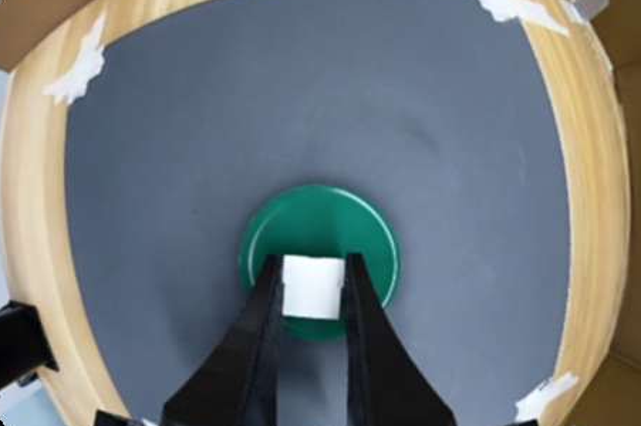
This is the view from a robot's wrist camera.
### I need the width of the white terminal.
0.022 meters

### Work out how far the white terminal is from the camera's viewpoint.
0.102 meters

